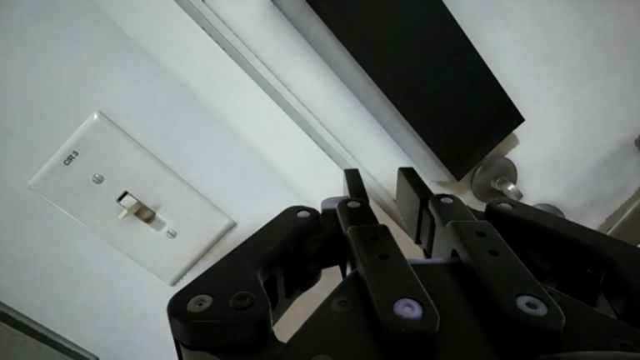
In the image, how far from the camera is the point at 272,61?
0.23m

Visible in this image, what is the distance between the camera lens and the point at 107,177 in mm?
226

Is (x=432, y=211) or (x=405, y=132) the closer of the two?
(x=432, y=211)

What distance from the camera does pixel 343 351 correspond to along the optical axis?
0.228 feet

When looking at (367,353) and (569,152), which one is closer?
(367,353)

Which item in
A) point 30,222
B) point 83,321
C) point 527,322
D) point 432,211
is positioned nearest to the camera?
point 527,322

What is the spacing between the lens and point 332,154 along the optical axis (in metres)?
0.25

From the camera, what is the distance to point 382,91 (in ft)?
0.70

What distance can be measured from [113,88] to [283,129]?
109 mm

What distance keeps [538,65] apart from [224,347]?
291mm

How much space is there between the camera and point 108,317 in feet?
0.85

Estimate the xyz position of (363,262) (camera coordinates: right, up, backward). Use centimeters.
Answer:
(1.1, -2.1, -8.5)

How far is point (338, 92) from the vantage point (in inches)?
9.54

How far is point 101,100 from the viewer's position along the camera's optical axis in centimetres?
21.7

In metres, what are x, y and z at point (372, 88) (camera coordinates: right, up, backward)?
(0.033, 0.058, -0.218)

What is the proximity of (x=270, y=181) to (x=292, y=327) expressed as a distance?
5.10 inches

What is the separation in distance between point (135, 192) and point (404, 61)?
0.20 metres
